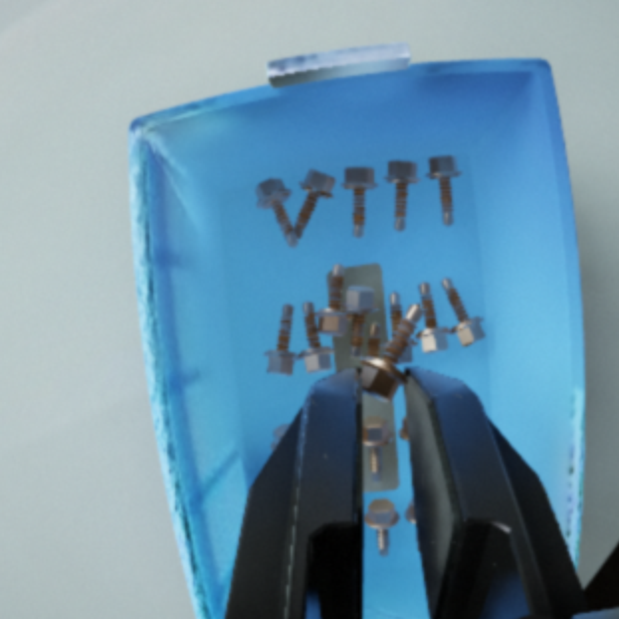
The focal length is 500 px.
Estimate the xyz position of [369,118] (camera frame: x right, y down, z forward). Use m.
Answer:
(0.013, -0.046, 0.114)

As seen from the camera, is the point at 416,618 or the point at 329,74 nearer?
the point at 329,74

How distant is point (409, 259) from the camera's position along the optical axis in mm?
148

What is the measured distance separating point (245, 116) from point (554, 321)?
0.080 m

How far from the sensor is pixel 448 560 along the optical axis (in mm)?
55

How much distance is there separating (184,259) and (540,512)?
9.5 cm

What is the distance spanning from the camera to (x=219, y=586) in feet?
0.362

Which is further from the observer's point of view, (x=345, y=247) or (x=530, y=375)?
(x=345, y=247)

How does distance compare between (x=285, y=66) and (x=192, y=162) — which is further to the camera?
(x=192, y=162)

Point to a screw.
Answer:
(377, 377)

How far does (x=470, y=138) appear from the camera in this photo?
134 mm

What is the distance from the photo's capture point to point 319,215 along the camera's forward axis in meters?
0.150

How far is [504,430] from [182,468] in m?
0.091

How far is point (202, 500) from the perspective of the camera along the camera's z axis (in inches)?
4.34

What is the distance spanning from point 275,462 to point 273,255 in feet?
0.290

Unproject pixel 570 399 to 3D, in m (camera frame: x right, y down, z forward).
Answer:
(0.055, 0.018, 0.095)

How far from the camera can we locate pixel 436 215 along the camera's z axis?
0.483 ft

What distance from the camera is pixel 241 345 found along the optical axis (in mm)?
152
